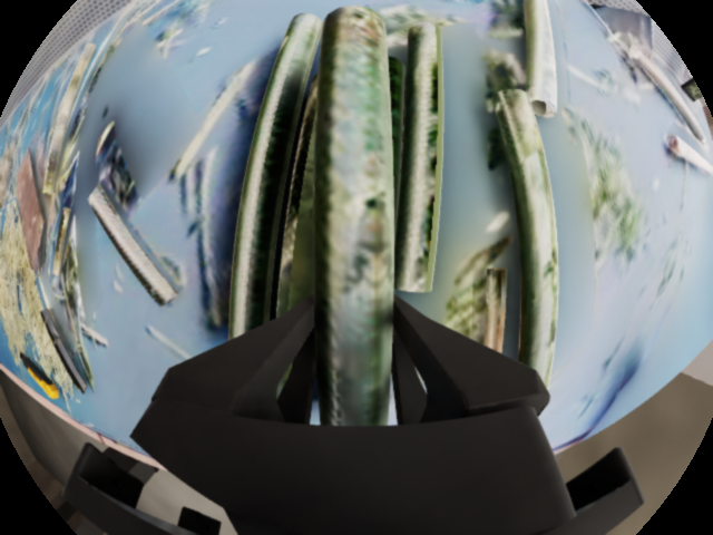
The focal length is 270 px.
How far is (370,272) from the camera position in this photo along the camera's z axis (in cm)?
8.7

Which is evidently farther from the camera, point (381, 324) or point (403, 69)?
point (403, 69)

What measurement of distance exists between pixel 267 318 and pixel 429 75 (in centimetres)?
17.9

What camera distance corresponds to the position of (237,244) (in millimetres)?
140

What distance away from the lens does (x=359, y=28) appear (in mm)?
79

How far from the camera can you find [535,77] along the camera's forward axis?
13.4 cm

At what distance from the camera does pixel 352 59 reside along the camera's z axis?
80 mm

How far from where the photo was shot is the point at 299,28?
126 millimetres

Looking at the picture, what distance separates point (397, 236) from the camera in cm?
14.7

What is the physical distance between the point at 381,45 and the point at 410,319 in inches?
4.28

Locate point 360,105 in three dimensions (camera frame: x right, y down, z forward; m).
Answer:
(0.001, -0.057, 0.082)

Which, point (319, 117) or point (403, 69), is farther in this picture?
point (403, 69)

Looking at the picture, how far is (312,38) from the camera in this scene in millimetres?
132

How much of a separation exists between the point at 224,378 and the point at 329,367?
55 millimetres

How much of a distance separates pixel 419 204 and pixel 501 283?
75mm

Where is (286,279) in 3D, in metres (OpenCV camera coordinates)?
(-0.038, 0.006, 0.141)

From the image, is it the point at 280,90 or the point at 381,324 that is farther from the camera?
the point at 280,90
